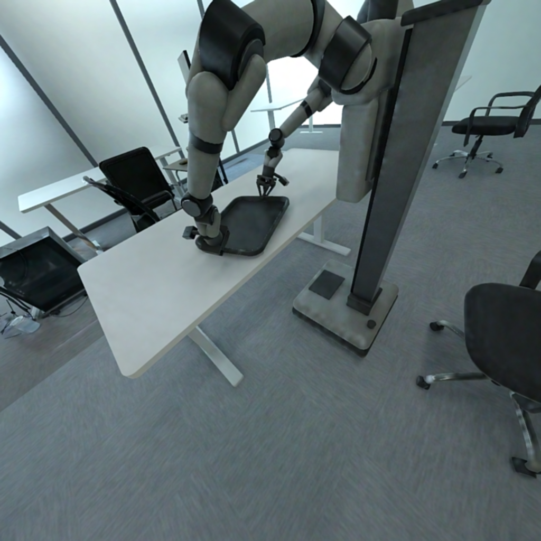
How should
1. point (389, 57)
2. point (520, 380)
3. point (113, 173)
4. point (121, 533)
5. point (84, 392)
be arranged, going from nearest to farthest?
point (389, 57), point (520, 380), point (121, 533), point (84, 392), point (113, 173)

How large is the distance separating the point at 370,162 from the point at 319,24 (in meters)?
0.333

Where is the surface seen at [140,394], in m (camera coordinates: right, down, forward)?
(-0.782, 0.744, 1.153)

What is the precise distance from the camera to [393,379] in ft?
3.262

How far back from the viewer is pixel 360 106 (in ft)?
1.637

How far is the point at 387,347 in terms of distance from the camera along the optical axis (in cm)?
109.9

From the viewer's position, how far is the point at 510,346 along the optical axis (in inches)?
24.52

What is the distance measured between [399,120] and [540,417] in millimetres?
1338

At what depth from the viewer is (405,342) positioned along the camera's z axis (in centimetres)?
110.3

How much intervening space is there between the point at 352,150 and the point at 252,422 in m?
1.241

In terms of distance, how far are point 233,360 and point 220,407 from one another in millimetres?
243

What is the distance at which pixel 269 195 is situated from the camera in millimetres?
1046

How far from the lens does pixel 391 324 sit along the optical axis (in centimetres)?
118.7

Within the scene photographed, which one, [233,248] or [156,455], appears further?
[156,455]

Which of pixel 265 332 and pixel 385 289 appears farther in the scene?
pixel 265 332

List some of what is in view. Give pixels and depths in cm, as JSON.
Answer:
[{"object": "electronic equipment", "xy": [44, 271], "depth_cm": 158.9}, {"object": "office chair", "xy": [511, 338], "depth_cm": 63.7}]

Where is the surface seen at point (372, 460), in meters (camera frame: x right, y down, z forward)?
(0.432, 0.805, 0.811)

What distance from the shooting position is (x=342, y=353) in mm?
1118
